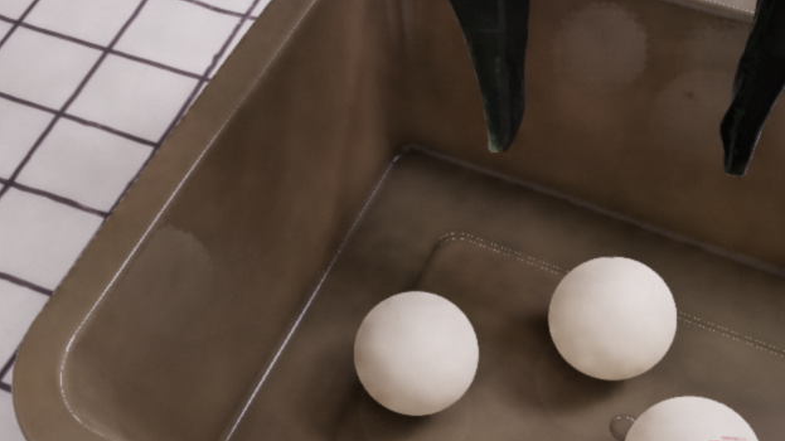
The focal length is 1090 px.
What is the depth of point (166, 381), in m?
0.33
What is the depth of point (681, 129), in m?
0.37
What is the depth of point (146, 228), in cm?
31.0
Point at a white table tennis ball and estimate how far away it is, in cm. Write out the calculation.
Position in the image: (411, 338)
Endpoints: (371, 308), (459, 396)
Span in the image = √((459 - 371)² + (396 - 308)²) = 124 px
True span ≈ 3.9 cm
Distance = focal length × true span / span in the image = 1090 × 3.9 / 124 = 34.3 cm
